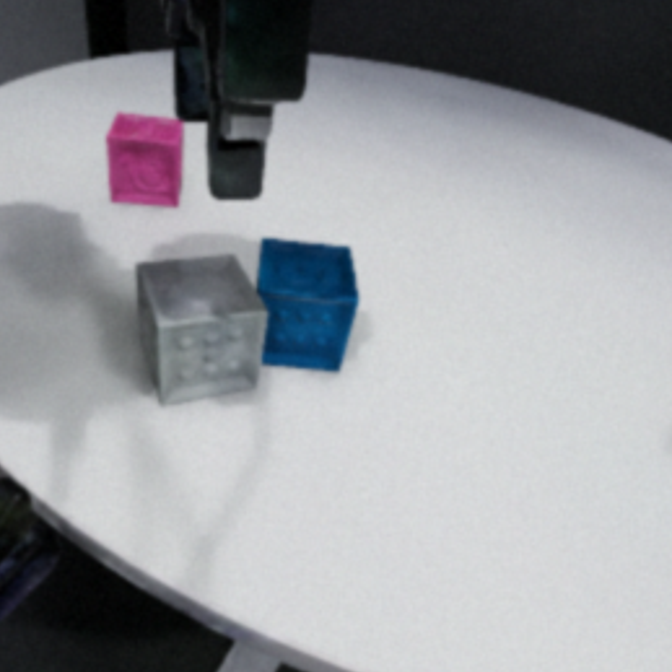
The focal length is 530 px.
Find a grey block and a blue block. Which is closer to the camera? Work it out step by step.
Grey block: at (227, 315), depth ≈ 25.2 cm
Blue block: at (315, 310), depth ≈ 28.8 cm
Depths: 25.2 < 28.8
Answer: grey block
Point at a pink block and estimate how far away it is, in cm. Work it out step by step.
Pixel: (133, 154)
Edge pixels: (140, 204), (148, 117)
Size in pixels = √((148 - 140)² + (204 - 117)²) = 87 px
Physical size ≈ 7.2 cm
Distance = focal length · physical size / size in pixels = 530 · 7.2 / 87 = 43.9 cm
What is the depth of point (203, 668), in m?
0.850
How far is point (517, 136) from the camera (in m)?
0.720
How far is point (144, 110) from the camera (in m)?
0.601
